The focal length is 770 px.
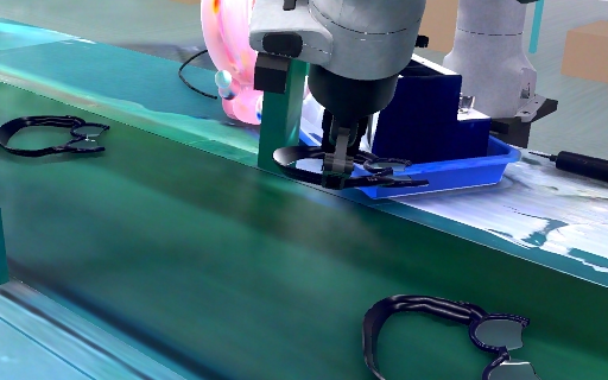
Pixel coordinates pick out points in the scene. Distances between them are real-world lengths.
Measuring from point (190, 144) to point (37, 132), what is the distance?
0.787ft

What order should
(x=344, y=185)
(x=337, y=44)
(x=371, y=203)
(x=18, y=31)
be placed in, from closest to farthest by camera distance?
(x=337, y=44) < (x=344, y=185) < (x=371, y=203) < (x=18, y=31)

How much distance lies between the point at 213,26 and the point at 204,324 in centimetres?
60.5

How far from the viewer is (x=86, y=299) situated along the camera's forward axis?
2.402ft

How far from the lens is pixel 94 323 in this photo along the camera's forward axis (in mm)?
695

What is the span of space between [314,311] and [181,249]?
0.18 m

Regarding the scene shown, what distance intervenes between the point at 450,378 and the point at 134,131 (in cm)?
72.5

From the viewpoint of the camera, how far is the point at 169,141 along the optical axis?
1.16m

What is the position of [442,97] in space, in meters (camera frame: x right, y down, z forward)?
(0.180, -0.120, 1.007)

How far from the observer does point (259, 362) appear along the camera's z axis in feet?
2.13

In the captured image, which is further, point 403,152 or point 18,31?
point 18,31

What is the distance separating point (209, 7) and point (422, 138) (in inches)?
15.63

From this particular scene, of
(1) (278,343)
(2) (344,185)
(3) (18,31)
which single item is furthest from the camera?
(3) (18,31)

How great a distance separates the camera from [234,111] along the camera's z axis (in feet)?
4.10

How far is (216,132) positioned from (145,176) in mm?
207

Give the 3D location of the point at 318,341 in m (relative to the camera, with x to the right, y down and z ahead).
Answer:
(0.013, 0.134, 0.682)

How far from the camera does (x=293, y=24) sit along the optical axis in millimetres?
581

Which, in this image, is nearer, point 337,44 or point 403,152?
point 337,44

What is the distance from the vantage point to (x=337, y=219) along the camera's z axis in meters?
0.93

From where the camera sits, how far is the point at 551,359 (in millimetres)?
670

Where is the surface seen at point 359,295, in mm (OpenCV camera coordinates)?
(54, 103, 760)

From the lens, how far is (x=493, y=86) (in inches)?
50.03

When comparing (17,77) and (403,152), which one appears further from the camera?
(17,77)
